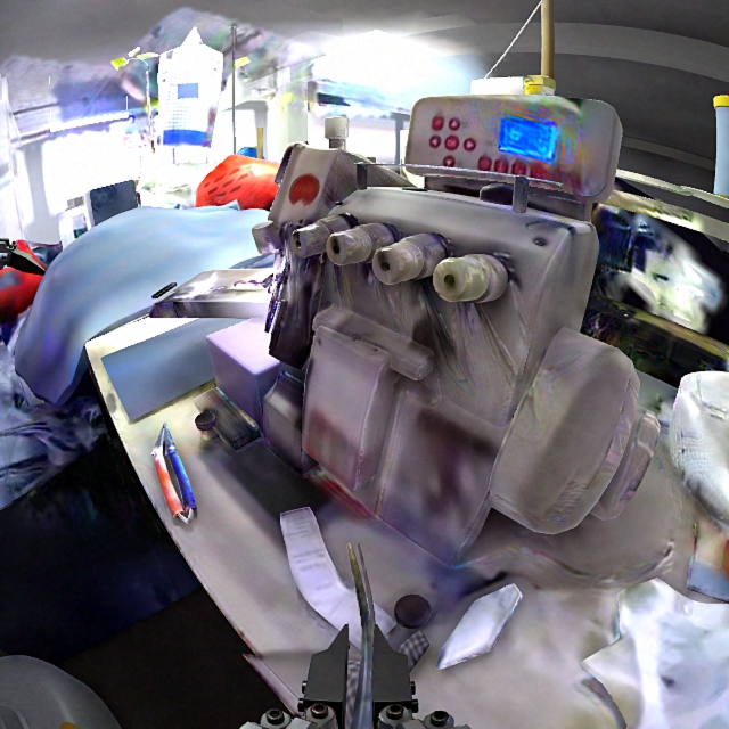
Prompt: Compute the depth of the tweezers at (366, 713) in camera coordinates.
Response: 9.8 cm

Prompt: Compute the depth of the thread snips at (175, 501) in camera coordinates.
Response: 27.1 cm

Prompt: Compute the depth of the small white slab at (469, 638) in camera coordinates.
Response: 17.8 cm

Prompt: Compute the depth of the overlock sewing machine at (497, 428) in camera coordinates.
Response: 20.2 cm

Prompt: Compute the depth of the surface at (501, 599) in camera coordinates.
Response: 19.9 cm

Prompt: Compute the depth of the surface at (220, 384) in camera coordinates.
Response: 38.2 cm

